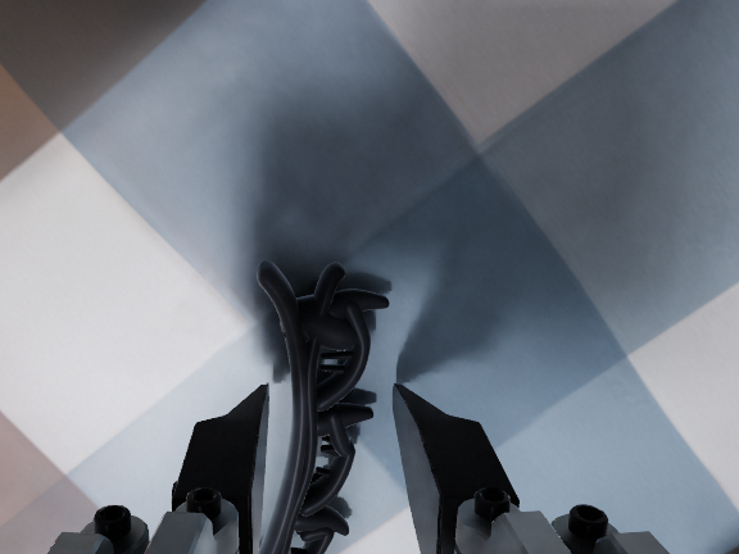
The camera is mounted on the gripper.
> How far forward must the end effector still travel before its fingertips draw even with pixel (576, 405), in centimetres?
0.7 cm
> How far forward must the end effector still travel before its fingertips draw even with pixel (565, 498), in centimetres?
0.7 cm
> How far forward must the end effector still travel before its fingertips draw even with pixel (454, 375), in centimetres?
0.7 cm
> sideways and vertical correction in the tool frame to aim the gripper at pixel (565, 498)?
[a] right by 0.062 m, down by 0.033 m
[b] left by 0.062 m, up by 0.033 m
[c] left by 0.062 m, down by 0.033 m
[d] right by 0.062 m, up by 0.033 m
a
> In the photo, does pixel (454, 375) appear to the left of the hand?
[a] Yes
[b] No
b
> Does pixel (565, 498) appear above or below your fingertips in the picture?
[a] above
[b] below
b
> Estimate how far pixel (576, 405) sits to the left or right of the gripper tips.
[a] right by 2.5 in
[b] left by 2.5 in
a
